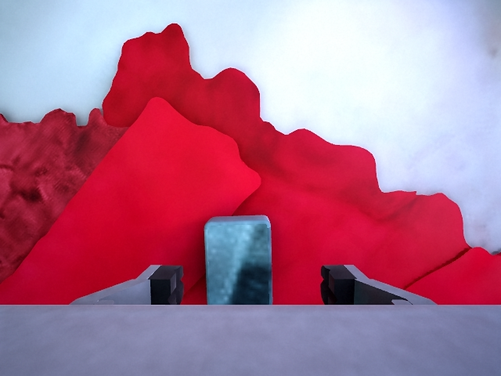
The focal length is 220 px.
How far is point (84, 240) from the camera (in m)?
0.17
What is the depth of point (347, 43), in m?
0.17
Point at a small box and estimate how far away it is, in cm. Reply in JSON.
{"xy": [232, 281], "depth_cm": 15.2}
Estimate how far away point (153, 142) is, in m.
0.17
